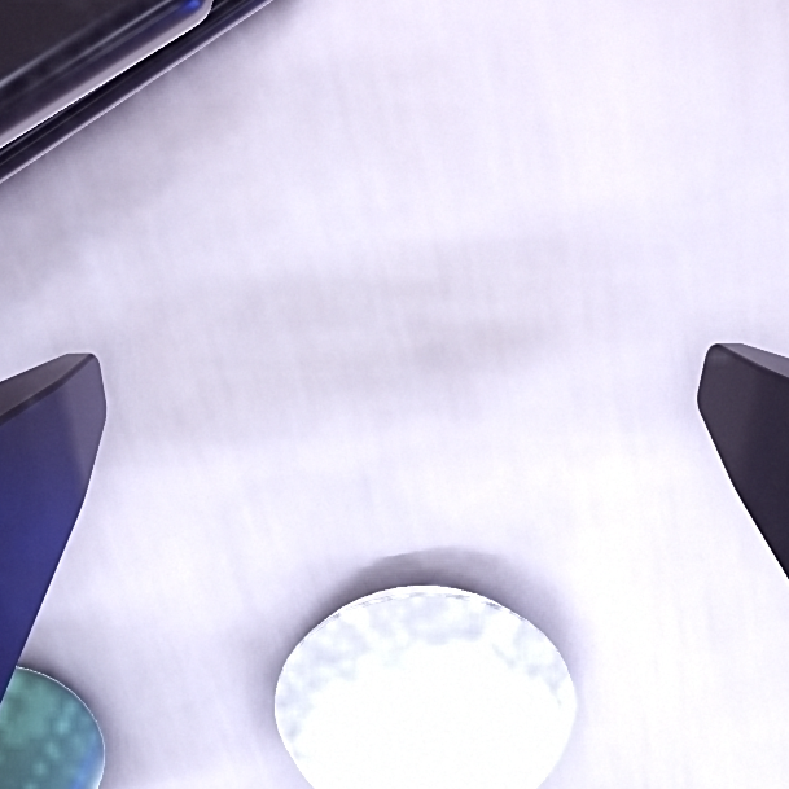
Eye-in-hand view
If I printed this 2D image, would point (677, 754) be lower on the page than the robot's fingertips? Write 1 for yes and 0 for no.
1
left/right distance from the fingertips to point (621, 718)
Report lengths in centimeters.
right by 5.0
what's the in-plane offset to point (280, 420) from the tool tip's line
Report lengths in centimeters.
left by 2.1 / down by 2.1
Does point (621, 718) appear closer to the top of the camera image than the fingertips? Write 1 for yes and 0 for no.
0
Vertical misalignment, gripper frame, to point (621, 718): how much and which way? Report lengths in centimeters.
down by 8.8
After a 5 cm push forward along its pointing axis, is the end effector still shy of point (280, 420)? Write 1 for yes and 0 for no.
0
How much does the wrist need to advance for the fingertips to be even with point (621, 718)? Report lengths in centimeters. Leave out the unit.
1.2
